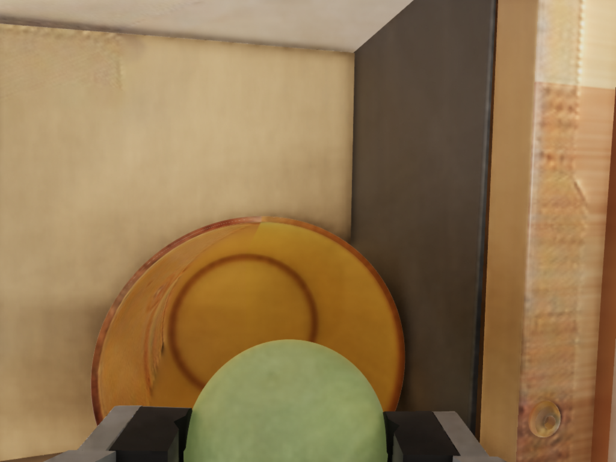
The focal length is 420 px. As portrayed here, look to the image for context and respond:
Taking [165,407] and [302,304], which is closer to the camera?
[165,407]

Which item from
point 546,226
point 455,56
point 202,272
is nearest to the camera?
point 546,226

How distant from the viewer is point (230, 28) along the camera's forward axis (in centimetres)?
14.3

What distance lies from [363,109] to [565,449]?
11.8 centimetres

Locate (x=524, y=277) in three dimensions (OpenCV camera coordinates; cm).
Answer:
(4.2, 0.9, 8.2)

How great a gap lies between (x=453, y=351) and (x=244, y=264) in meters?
0.080

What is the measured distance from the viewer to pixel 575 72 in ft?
0.264

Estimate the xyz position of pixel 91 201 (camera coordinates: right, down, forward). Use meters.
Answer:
(-0.074, -0.010, 0.145)

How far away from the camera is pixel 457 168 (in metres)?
0.101

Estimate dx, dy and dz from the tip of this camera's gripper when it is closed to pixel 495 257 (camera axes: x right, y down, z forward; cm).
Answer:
(4.4, -3.8, 0.1)

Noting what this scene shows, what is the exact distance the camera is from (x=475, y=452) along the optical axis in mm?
71

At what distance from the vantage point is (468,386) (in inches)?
3.82

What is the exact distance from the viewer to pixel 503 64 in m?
0.086

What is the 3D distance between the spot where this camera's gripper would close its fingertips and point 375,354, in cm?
5.2

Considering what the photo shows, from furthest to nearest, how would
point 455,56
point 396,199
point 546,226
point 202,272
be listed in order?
1. point 202,272
2. point 396,199
3. point 455,56
4. point 546,226

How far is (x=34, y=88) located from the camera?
138mm

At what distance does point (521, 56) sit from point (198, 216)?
0.366 ft

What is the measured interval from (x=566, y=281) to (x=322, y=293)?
0.278 ft

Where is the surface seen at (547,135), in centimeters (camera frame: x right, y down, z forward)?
(4.5, -1.8, 8.0)

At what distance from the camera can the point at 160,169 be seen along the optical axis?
0.490ft

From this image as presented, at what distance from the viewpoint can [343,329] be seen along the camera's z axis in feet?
0.486

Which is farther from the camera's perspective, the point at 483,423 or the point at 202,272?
the point at 202,272

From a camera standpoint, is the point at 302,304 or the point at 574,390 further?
the point at 302,304

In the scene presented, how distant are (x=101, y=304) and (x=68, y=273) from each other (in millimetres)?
15

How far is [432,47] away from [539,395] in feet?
0.284

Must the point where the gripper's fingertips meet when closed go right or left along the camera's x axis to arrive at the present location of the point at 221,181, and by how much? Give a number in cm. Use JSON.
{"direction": "left", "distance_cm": 2.7}
